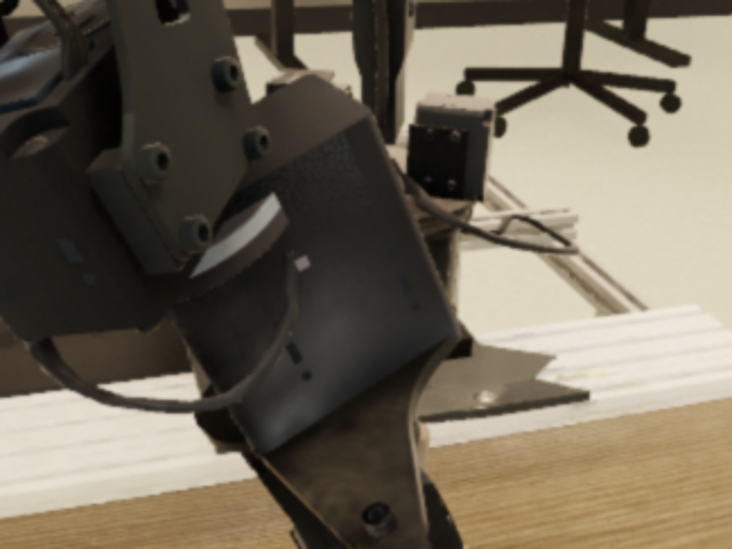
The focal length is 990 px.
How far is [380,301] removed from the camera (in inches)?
7.12

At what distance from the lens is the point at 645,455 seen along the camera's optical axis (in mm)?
434

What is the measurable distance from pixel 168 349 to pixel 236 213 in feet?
1.631

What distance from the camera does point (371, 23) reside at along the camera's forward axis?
0.444 m

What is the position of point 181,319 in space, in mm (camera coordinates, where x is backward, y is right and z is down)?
(-165, -31, 8)

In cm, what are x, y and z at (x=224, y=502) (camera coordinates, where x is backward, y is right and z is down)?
(-40.1, -5.7, 9.2)

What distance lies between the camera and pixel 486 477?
1.372 ft

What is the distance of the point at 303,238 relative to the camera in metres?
0.169

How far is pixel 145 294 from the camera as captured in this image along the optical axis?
0.459 feet

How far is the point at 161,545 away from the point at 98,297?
260 millimetres

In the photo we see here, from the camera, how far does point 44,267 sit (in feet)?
0.458

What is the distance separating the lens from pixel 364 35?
448mm

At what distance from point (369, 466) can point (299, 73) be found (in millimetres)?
345

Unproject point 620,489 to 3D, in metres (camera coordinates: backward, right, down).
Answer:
(-0.413, 0.106, 0.090)

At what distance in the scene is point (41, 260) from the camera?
0.139 metres
